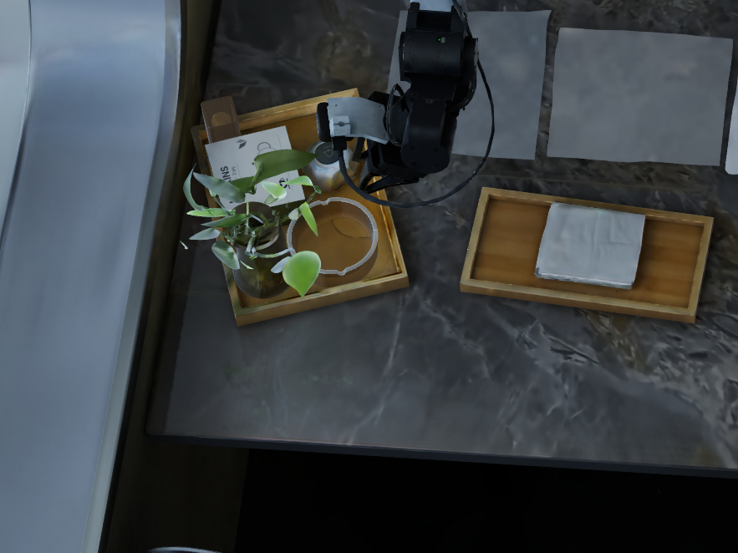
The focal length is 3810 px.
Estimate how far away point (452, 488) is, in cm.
516.8
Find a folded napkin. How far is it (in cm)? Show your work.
Position in the image: (585, 256)
Endpoints: (542, 238), (640, 252)
Apparent size = sqrt((640 - 542)^2 + (252 - 238)^2) = 99 px
Physical size ≈ 11.8 cm
Distance = focal length * physical size / apparent size = 3810 * 11.8 / 99 = 454.1 cm
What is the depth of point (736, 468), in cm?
435.3
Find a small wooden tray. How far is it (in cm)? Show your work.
Position in the image: (516, 251)
Endpoints: (469, 238), (705, 270)
Apparent size = sqrt((705 - 469)^2 + (270 - 238)^2) = 238 px
Physical size ≈ 28.1 cm
Distance = focal length * physical size / apparent size = 3810 * 28.1 / 238 = 449.8 cm
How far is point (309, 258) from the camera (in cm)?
430.2
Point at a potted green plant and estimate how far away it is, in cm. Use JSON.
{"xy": [258, 271], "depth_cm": 449.9}
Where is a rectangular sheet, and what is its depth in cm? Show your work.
Position in the image: (631, 119)
Endpoints: (552, 90), (725, 103)
Apparent size = sqrt((725 - 552)^2 + (103 - 90)^2) = 173 px
Physical size ≈ 21.0 cm
Distance = focal length * physical size / apparent size = 3810 * 21.0 / 173 = 462.5 cm
